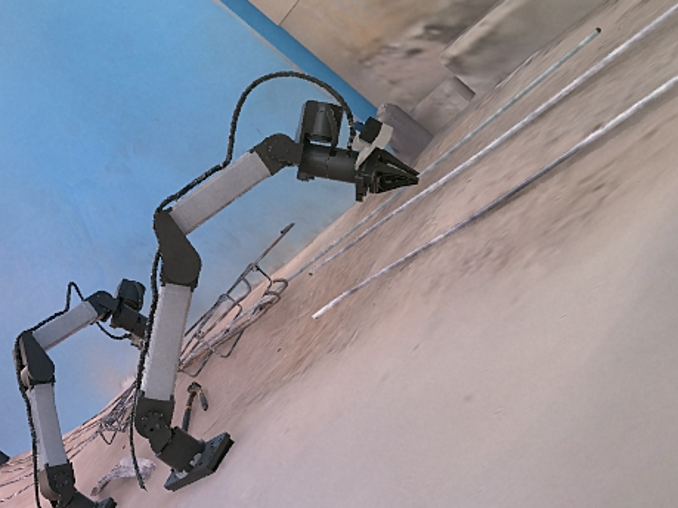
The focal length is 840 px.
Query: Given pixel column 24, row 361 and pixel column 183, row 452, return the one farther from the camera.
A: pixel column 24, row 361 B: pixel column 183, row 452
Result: A
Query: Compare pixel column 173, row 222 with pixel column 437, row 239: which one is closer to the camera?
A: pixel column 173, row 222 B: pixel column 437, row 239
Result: B
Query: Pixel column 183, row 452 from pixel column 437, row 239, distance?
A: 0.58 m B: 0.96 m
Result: A
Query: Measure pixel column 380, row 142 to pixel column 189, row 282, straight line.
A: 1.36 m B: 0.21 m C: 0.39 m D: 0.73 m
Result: C
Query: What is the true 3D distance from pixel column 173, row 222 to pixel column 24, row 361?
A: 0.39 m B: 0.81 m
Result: B
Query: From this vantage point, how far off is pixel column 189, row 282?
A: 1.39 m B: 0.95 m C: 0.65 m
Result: A
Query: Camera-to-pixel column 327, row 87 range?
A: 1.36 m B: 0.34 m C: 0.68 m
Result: A
